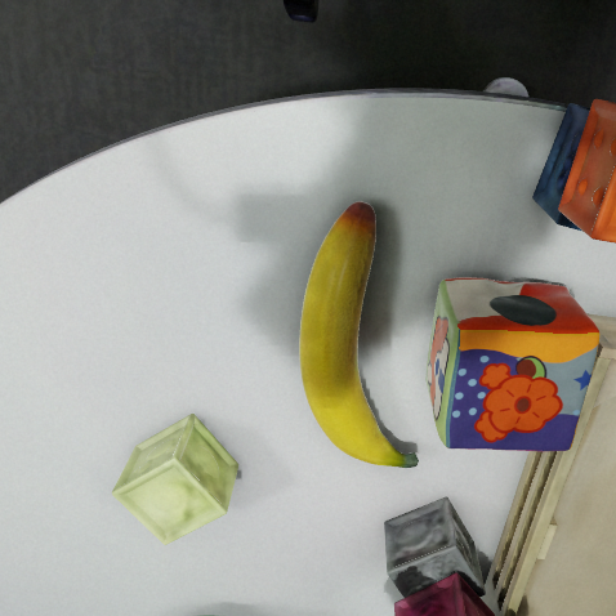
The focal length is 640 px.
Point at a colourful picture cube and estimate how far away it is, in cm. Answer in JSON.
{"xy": [482, 351], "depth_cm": 33.9}
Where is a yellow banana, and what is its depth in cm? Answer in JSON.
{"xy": [335, 410], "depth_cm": 40.5}
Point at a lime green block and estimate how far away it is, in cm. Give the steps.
Pixel: (155, 489)
Edges: (136, 519), (221, 443)
Size in pixels = sqrt((221 - 136)^2 + (519 - 443)^2) = 114 px
Actual size: about 7.5 cm
Distance from the camera = focal length * actual size / size in pixels = 640 * 7.5 / 114 = 42.1 cm
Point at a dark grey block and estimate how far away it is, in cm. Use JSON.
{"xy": [442, 550], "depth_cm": 44.2}
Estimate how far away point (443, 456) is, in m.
0.47
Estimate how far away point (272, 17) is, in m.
0.98
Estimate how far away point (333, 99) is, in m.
0.35
